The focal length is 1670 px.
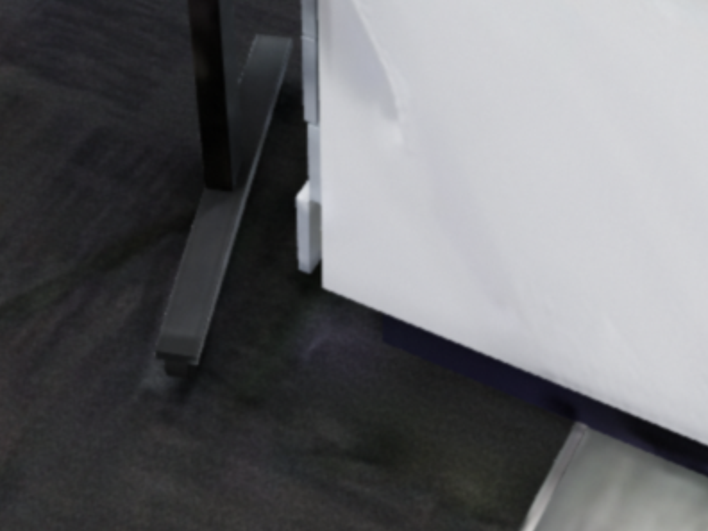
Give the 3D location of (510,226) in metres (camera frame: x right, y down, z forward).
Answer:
(0.188, -0.047, 2.009)

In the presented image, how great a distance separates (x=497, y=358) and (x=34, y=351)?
0.648 metres

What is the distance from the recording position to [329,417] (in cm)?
226.0

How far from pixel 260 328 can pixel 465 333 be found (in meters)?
0.319

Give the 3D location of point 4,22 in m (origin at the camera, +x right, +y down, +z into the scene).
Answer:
(-0.586, -0.408, 2.772)

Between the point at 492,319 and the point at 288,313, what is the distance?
0.349 m

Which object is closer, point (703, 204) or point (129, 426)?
point (703, 204)

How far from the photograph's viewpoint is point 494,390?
2290 millimetres

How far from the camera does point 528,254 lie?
2.031 m

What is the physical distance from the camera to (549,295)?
206.7 centimetres

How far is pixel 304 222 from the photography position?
2202 mm

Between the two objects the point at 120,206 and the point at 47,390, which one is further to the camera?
the point at 120,206

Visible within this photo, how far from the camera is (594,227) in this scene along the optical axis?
1.941 metres

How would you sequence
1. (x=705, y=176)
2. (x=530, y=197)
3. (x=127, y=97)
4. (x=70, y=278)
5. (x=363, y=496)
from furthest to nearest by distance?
(x=127, y=97), (x=70, y=278), (x=363, y=496), (x=530, y=197), (x=705, y=176)

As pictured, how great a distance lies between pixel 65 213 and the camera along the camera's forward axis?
249.6 cm

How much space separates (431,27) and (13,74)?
1068 millimetres

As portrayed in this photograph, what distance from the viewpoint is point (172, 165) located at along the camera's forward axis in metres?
2.561
